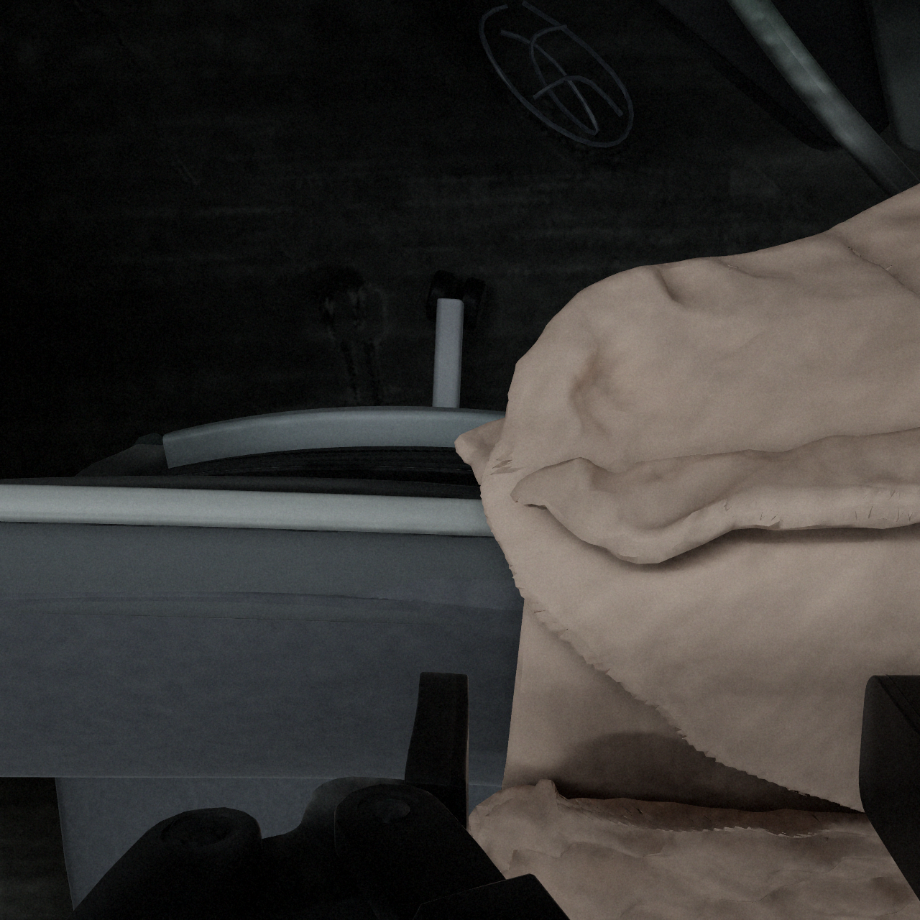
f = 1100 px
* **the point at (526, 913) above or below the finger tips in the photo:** Below
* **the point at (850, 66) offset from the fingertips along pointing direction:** 12 inches
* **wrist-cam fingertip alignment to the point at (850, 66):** Right: 5 inches; up: 5 inches
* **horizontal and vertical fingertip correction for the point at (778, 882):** Right: 1 inch; down: 2 inches
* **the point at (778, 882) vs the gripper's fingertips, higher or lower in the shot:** Lower
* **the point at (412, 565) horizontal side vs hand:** Left
